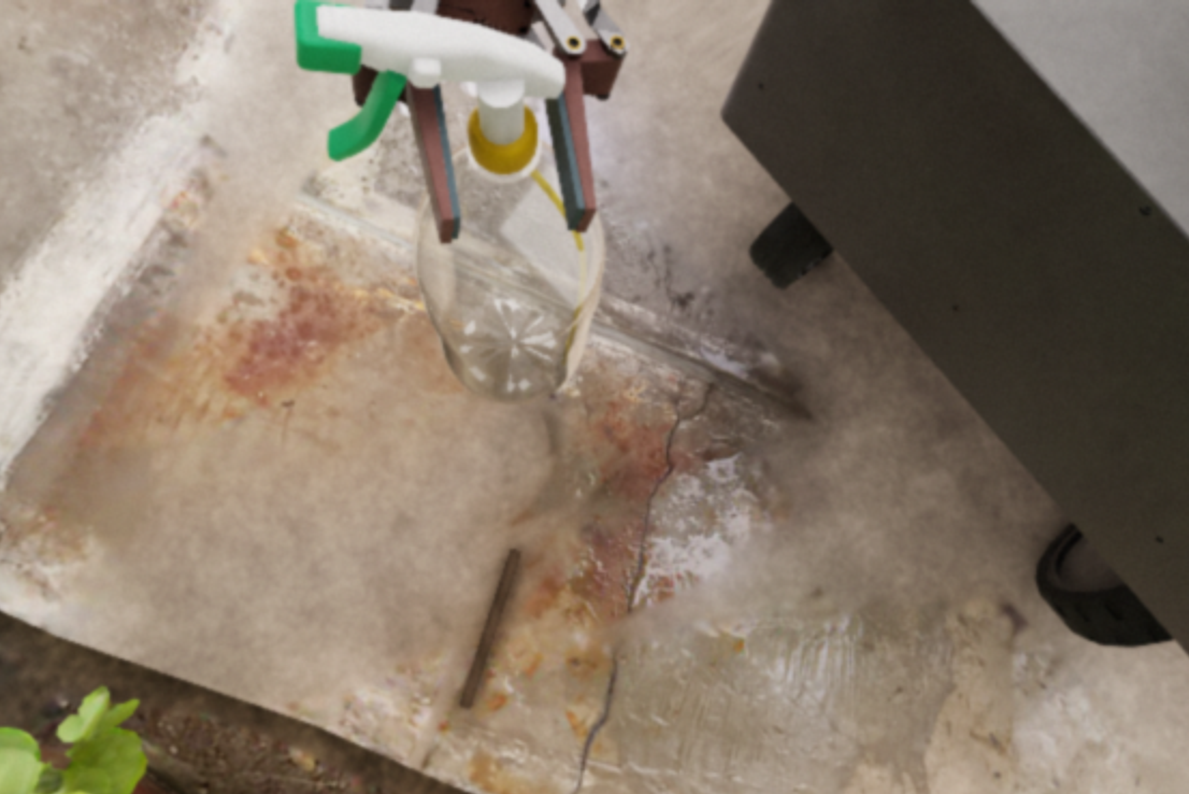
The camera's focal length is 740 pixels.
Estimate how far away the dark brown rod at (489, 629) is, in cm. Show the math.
Real size ≈ 13.3 cm
Endpoints: (464, 707), (515, 551)
Size in pixels = sqrt((515 - 464)^2 + (707 - 551)^2) = 164 px
Depth = focal length * real size / size in pixels = 740 * 13.3 / 164 = 60.0 cm
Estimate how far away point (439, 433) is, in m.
0.648
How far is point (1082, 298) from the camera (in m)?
0.348
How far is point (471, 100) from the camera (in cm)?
69.0
